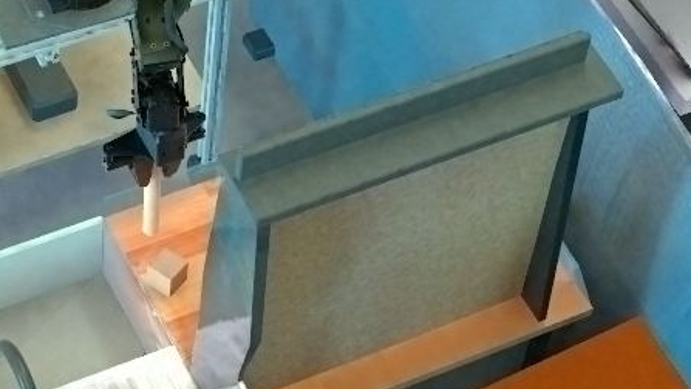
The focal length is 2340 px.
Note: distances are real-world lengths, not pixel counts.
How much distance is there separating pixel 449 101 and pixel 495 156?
5.10 inches

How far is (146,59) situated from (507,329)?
49.2 cm

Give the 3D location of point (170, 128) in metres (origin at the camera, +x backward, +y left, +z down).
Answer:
(-2.072, 0.155, -0.058)

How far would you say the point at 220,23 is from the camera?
2.740 meters

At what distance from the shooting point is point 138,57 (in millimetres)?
2026

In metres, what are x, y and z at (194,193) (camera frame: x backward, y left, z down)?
(-2.348, 0.152, -0.001)

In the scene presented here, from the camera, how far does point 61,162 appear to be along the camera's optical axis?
3.027m

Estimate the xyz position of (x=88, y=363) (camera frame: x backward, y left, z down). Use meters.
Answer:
(-2.324, 0.255, 0.168)

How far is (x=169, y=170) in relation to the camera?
2.164 m

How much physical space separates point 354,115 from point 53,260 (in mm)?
526

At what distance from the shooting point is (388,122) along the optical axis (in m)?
1.943

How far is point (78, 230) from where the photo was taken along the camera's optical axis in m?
2.310

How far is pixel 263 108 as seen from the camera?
3114 mm

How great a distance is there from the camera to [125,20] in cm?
241.2

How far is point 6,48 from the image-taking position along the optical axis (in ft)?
7.704
